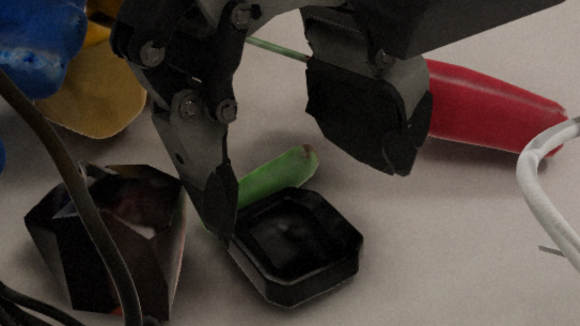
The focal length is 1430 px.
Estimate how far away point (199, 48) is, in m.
0.47
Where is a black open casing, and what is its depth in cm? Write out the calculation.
Pixel: (310, 244)
Edges: (242, 270), (346, 218)
Size in the image = √((346 − 242)² + (270 − 218)²) = 116 px
True size ≈ 4.4 cm
Distance = focal length × true size / size in the image = 1430 × 4.4 / 116 = 54.2 cm
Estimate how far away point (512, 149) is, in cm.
56.8
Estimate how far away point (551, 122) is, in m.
0.56
